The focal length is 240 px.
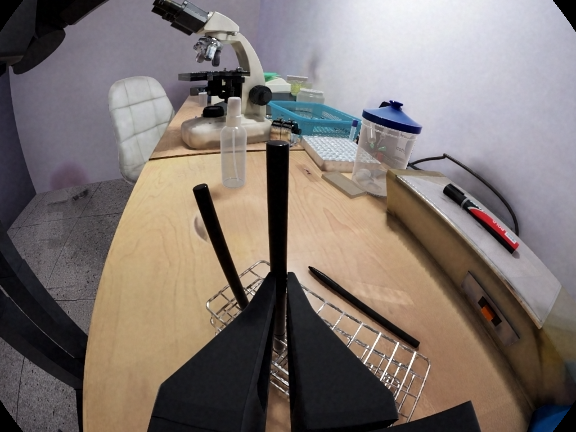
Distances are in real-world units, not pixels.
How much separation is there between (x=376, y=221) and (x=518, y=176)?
29.8cm

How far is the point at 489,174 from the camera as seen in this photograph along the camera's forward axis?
0.337 m

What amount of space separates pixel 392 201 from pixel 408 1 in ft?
1.898

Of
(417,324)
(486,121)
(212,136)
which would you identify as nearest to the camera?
(417,324)

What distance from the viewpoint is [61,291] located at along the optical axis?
1.033m

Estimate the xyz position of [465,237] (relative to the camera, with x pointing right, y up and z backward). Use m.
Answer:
(0.193, -0.023, -0.205)

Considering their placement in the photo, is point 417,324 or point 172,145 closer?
point 417,324

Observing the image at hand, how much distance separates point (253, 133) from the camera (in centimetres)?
54.6

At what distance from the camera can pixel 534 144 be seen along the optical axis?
23.1cm

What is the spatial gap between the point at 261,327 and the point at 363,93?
0.797 metres

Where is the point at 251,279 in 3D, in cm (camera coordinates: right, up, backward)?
(-3.8, -6.7, -23.8)

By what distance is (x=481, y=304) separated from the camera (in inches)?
7.50

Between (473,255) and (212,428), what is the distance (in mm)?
271

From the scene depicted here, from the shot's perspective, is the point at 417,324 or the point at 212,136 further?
the point at 212,136

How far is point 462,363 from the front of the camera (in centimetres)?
16.0

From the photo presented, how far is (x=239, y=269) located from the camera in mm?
248

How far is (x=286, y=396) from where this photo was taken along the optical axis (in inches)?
5.70
